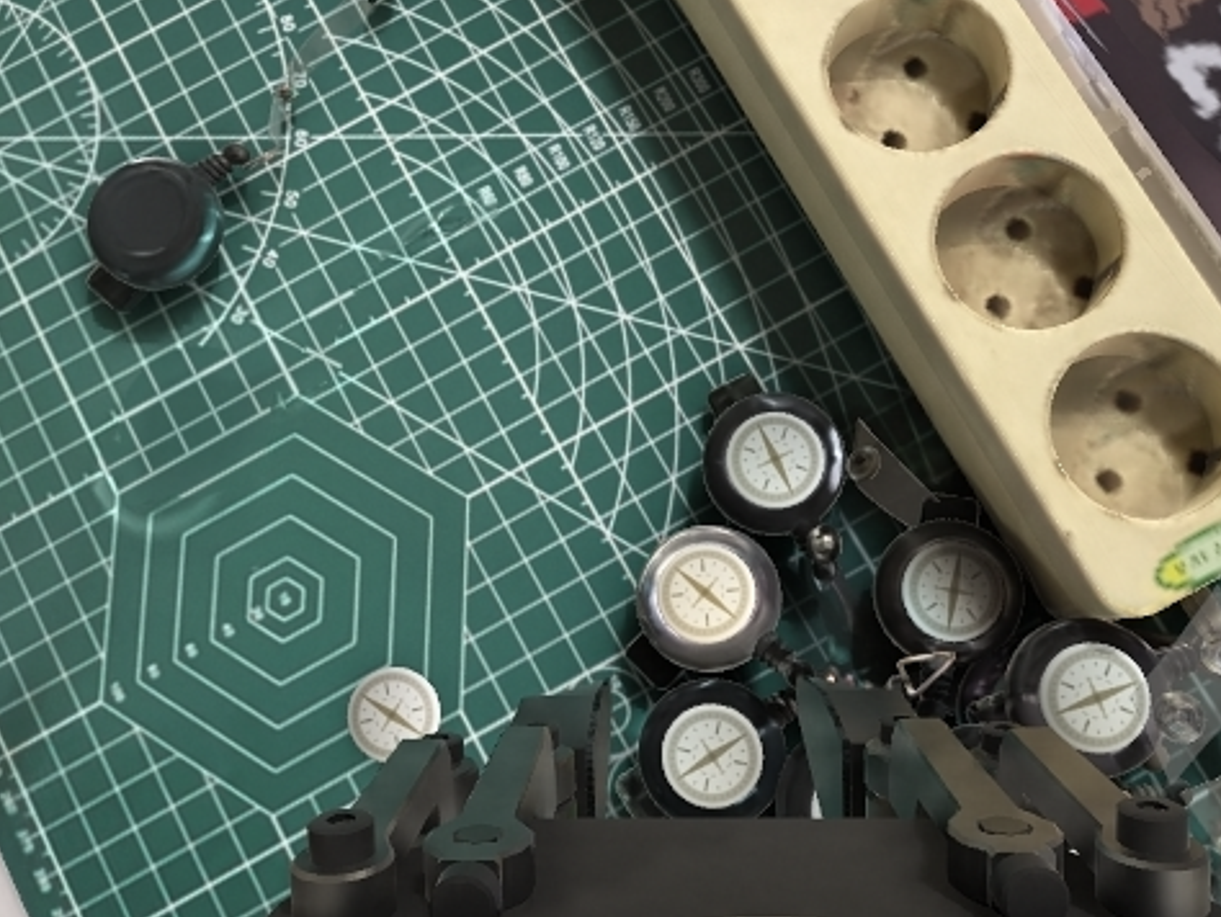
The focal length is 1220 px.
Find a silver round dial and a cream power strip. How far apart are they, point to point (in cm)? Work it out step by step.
Silver round dial: at (707, 583), depth ~ 26.8 cm
Cream power strip: at (1098, 349), depth ~ 25.7 cm
Offset across the image ~ 9.7 cm
Depth offset = 26.8 - 25.7 = 1.1 cm
Total distance = sqrt(offset across the image**2 + depth offset**2) = sqrt(9.7**2 + 1.1**2) = 9.8 cm
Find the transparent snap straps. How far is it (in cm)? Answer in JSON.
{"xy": [1219, 634], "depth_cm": 23.2}
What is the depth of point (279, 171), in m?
0.309
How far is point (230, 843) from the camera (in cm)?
28.2
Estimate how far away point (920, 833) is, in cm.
13.5
